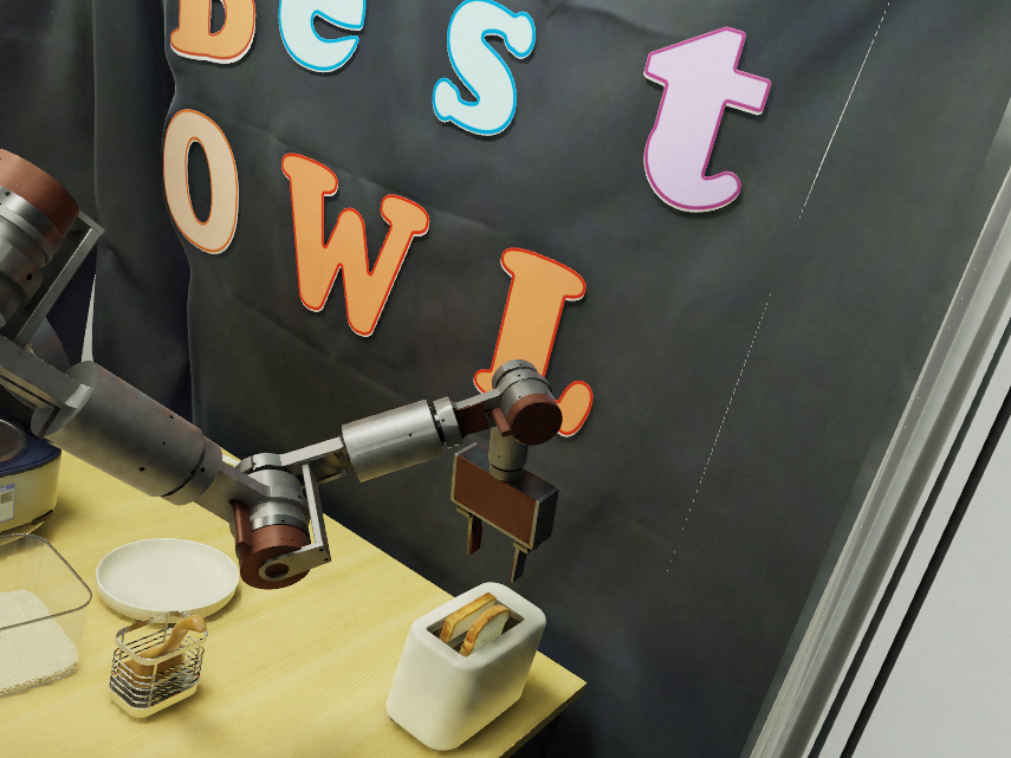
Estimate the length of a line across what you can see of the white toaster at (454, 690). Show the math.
Actual span ≈ 26.8 cm
Edge pixels: (433, 750), (494, 583)
Span in pixels = √((494 − 433)² + (750 − 583)²) = 178 px
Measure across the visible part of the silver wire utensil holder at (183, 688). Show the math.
Actual span ≈ 11.9 cm
Edge pixels: (113, 658), (201, 669)
Span in pixels = √((201 − 113)² + (669 − 658)²) = 89 px
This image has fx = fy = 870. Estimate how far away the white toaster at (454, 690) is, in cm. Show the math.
Distance from the camera = focal length × actual span ÷ span in pixels = 870 × 26.8 ÷ 178 = 131.0 cm
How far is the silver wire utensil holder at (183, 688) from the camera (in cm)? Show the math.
Distance from the camera = focal length × actual span ÷ span in pixels = 870 × 11.9 ÷ 89 = 116.3 cm
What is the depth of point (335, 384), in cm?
175.0
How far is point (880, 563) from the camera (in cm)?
115.0
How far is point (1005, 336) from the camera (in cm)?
128.9
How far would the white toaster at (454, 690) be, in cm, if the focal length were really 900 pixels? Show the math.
Distance from the camera = focal length × actual span ÷ span in pixels = 900 × 26.8 ÷ 178 = 135.5 cm
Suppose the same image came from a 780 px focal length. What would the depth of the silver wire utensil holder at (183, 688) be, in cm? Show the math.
Distance from the camera = focal length × actual span ÷ span in pixels = 780 × 11.9 ÷ 89 = 104.3 cm
